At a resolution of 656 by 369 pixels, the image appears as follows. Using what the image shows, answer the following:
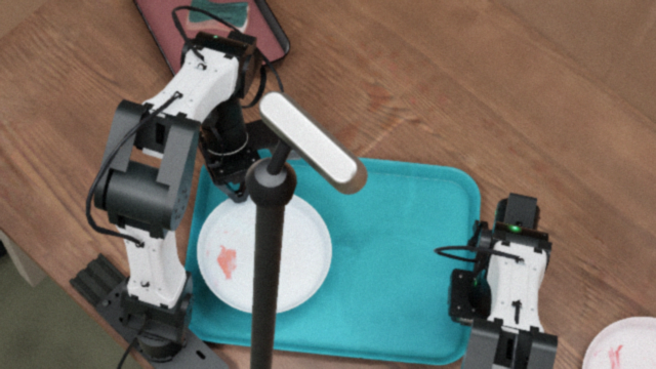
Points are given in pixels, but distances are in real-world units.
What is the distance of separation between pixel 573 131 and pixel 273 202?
3.651ft

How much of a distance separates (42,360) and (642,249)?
1.248 m

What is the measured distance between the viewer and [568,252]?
5.873ft

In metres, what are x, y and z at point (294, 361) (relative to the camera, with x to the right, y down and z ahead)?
(-0.046, 0.244, 1.711)

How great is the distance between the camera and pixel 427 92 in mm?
1899

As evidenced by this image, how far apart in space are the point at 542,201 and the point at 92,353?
41.90 inches

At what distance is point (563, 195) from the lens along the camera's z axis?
1829mm

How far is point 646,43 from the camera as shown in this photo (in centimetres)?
176.5

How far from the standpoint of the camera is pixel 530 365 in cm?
128.4

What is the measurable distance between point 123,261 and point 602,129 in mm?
742

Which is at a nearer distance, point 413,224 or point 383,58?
point 413,224

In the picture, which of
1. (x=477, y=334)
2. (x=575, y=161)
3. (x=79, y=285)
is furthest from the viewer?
(x=575, y=161)

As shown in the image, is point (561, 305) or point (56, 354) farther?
point (56, 354)

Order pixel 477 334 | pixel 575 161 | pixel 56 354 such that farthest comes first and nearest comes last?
pixel 56 354
pixel 575 161
pixel 477 334

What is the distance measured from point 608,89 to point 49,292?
1.230 m

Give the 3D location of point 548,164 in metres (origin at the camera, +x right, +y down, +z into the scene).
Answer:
(0.330, -0.030, 1.851)

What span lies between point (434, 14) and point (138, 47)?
0.467 metres

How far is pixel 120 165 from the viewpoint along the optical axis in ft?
4.403

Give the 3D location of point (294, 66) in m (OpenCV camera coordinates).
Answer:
(-0.052, -0.183, 1.914)

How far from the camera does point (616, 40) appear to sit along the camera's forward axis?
5.946ft

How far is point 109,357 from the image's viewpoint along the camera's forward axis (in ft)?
8.096

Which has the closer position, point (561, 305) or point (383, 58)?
point (561, 305)

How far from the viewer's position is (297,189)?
181.9 cm
